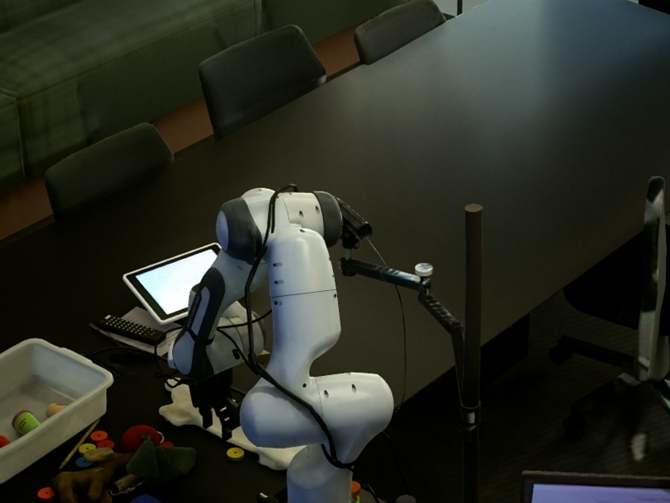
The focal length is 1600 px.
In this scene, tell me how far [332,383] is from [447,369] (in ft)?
3.35

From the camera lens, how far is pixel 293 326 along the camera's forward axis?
2609 mm

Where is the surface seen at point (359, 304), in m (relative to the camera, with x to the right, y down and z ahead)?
(0.060, 0.128, 3.857)

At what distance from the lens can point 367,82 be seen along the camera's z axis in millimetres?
4979

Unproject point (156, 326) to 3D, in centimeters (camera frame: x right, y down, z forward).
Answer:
(-42.0, 17.6, 378.4)

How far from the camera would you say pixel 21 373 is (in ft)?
11.66

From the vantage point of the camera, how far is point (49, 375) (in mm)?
3561

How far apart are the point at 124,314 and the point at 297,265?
4.291 feet

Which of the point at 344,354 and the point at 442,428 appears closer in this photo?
the point at 344,354

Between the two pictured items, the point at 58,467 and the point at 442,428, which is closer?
the point at 58,467

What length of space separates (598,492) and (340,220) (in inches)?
24.67

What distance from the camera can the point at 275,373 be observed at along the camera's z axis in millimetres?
2614

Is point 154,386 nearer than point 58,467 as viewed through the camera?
No

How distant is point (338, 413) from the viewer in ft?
8.55

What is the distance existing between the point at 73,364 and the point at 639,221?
5.144 feet

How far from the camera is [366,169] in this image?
447.1 centimetres

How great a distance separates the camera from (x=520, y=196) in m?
4.32

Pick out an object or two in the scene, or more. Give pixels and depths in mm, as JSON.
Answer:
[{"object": "brown plush toy", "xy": [96, 477], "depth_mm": 3207}]
